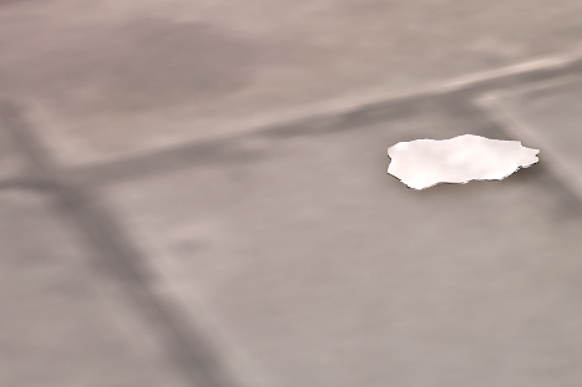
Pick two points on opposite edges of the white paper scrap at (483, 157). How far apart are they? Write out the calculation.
True size ≈ 3.5 cm
Edge pixels: (388, 168), (539, 152)
Size in pixels = √((539 − 388)² + (168 − 152)²) = 152 px
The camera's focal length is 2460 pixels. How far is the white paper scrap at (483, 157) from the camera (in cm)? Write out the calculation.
Depth = focal length × true size / size in pixels = 2460 × 3.5 / 152 = 56.6 cm
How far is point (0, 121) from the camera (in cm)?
57.8
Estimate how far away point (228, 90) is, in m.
0.592
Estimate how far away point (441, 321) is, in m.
0.499
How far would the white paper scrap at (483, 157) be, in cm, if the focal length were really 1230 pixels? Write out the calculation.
Depth = focal length × true size / size in pixels = 1230 × 3.5 / 152 = 28.3 cm
